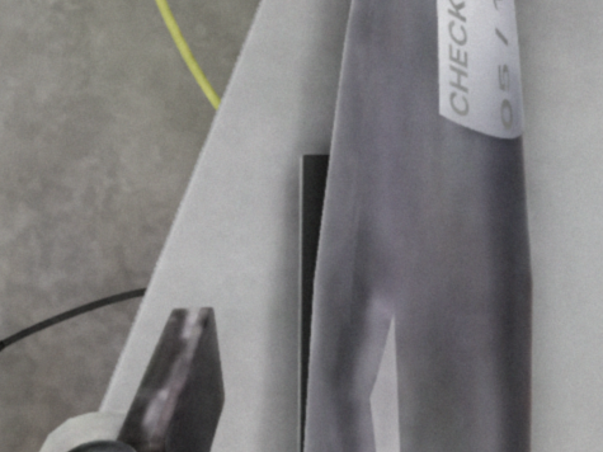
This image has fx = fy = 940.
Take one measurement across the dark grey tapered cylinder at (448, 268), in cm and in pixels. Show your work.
Physical size ≈ 5.2 cm
Edges: (299, 267), (531, 269)
Size in pixels = sqrt((531 - 299)^2 + (269 - 267)^2) = 232 px
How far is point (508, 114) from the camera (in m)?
0.189
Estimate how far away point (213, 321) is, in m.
0.163
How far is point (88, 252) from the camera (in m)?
0.962
